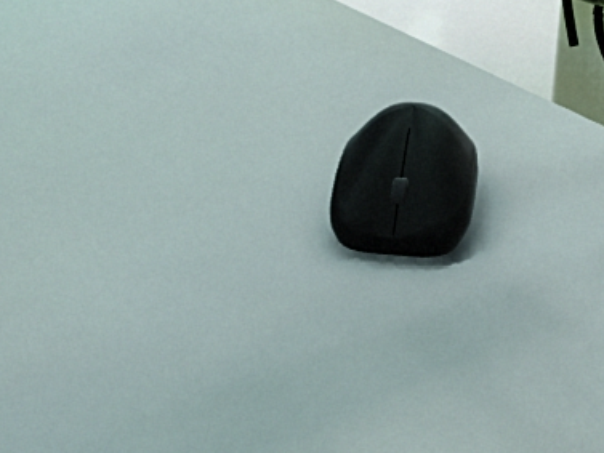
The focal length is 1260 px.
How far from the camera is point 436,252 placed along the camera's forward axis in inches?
18.53

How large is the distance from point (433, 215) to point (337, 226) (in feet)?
0.120

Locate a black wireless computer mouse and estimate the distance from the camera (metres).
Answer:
(394, 199), 0.476 metres

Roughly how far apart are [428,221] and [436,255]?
0.53 inches

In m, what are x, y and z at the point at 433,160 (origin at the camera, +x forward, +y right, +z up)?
(0.486, 0.051, 0.025)

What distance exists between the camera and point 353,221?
0.472m

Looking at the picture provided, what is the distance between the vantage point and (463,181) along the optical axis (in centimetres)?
48.6

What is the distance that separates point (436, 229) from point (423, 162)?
3.2cm

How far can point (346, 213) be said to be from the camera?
475 millimetres

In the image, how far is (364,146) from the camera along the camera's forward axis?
49.7 cm

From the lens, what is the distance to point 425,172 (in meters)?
0.483

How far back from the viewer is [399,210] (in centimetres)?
47.4

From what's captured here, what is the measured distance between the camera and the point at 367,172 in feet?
1.593

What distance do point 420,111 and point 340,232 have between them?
68 millimetres

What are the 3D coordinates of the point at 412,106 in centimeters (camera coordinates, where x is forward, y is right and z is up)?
(51.3, 4.5, 4.9)
